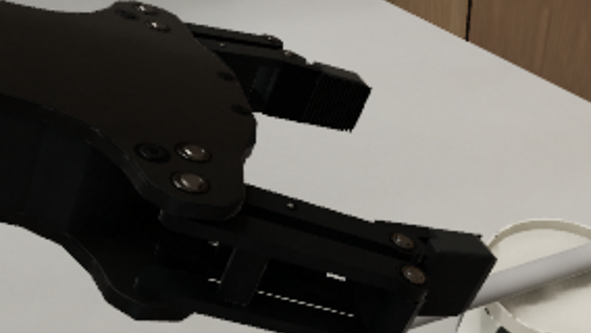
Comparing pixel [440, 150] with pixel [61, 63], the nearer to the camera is pixel [61, 63].
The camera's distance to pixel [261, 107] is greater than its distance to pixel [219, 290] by 77mm.
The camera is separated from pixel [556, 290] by 223mm.
